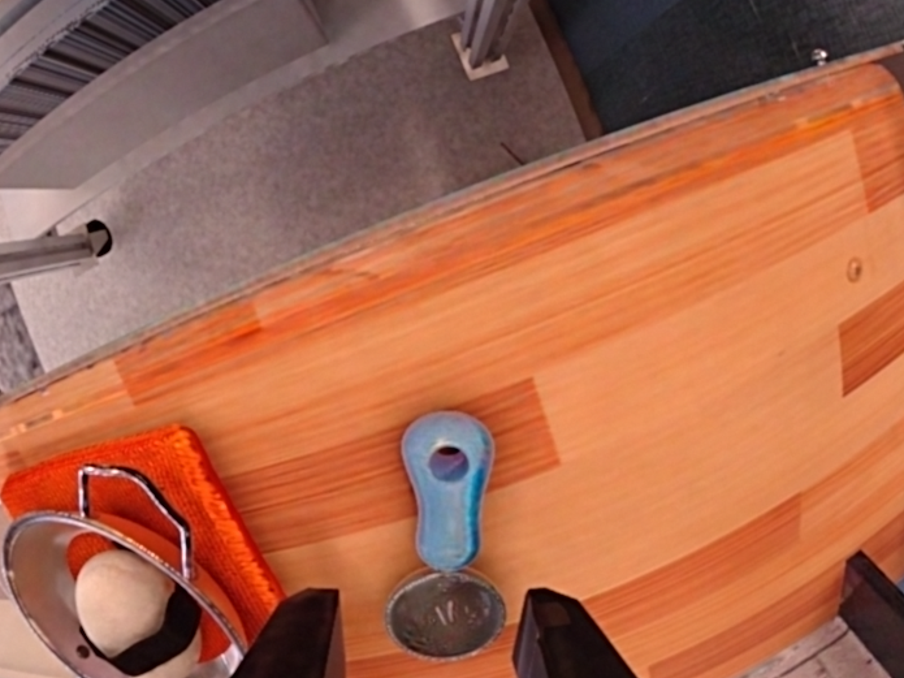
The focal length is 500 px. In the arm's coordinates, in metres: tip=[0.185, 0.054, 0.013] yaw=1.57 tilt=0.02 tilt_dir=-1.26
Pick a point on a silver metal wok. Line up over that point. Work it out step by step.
Silver metal wok: pixel (59, 627)
Where the gripper would land: (432, 522)
Gap right in the image: about -0.141 m
Gap up in the image: about -0.067 m
Image right, in the arm's axes = (cos(yaw), sin(yaw)) = (cos(1.57), sin(1.57)) = (0.001, 1.000)
Image up, in the arm's axes = (-sin(yaw), cos(yaw)) = (-1.000, 0.001)
Move = gap right * image right + gap up * image up = -0.141 * (0.001, 1.000) + (-0.067) * (-1.000, 0.001) = (0.067, -0.141) m
New position = tip + move = (0.185, 0.054) + (0.067, -0.141) = (0.252, -0.087) m
Length of the move = sqrt(0.067^2 + (-0.141)^2) = 0.156 m
Lined up before the move (within 0.02 m)? 0.156 >= 0.02, so no
